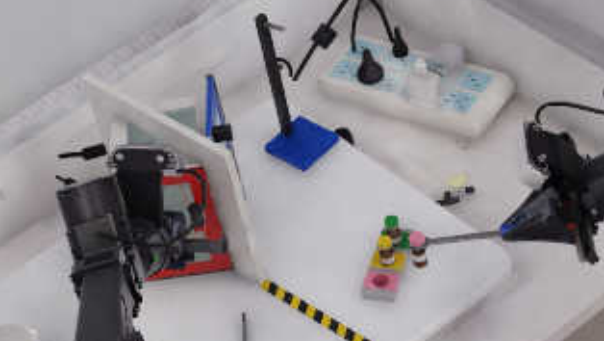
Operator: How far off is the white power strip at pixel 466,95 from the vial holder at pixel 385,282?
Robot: about 0.35 metres
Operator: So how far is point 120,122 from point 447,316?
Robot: about 0.43 metres
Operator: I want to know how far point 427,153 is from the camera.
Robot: about 2.19 metres
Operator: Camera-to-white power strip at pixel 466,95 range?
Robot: about 2.21 metres
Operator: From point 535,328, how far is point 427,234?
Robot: about 0.16 metres
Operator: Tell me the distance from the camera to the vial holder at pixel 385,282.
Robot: about 1.96 metres
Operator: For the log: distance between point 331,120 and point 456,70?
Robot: about 0.17 metres
